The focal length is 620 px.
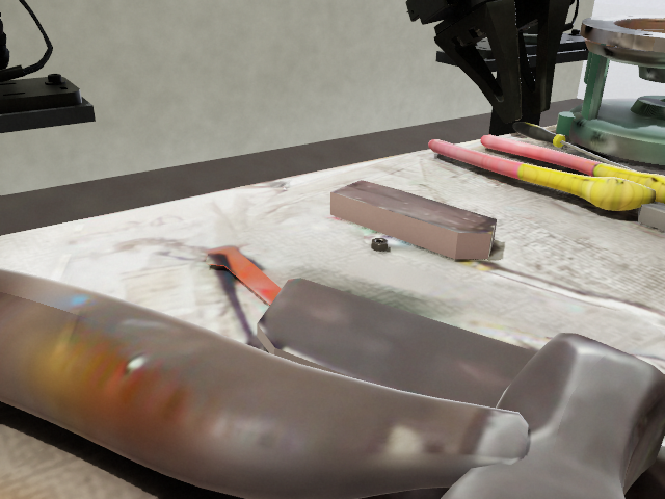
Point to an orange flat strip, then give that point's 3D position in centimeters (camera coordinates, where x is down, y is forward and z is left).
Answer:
(232, 255), at (0.2, 26.0, 4.2)

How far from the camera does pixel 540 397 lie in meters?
0.14

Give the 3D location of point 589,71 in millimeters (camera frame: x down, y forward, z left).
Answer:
(-114, 400, -165)

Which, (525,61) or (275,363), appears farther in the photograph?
(525,61)

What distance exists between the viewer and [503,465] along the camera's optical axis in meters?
0.12

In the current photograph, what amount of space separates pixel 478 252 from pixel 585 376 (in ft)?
0.39

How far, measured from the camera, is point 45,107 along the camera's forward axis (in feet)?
1.49

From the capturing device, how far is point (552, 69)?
418mm

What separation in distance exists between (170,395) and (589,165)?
0.29 m

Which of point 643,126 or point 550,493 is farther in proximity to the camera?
point 643,126

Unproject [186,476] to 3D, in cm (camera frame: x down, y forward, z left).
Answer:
(4.9, 13.5, 3.1)

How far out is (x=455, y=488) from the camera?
0.380ft

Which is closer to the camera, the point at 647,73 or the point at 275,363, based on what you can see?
the point at 275,363

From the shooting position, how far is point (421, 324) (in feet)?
0.68

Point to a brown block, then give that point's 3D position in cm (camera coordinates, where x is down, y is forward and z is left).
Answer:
(434, 231), at (-0.8, 26.5, -4.3)

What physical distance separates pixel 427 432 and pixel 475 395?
56 mm

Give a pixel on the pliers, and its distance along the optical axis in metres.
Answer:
(631,188), 0.296 metres

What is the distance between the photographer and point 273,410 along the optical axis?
0.13 metres

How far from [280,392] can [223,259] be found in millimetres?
129

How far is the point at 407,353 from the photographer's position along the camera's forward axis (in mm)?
192

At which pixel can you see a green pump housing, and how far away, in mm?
(641,37), 348 mm
